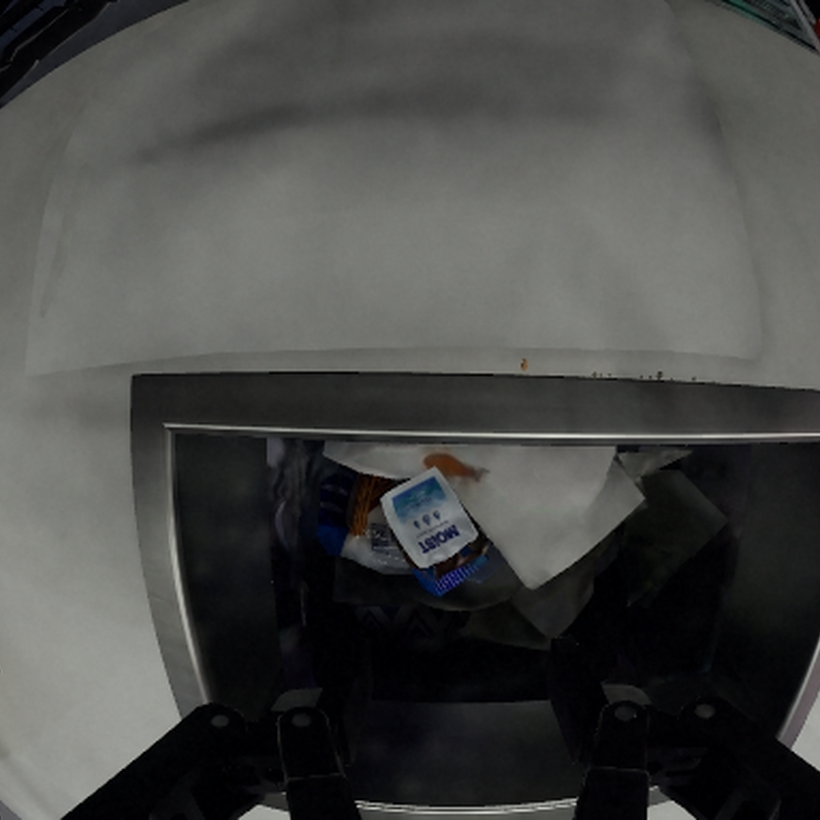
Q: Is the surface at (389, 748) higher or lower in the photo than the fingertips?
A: lower
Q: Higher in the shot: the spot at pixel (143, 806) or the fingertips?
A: the fingertips
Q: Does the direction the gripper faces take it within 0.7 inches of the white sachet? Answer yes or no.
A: no
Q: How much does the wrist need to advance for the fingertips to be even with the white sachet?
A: 5.4 inches
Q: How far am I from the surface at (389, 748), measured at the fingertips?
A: 3.6 inches
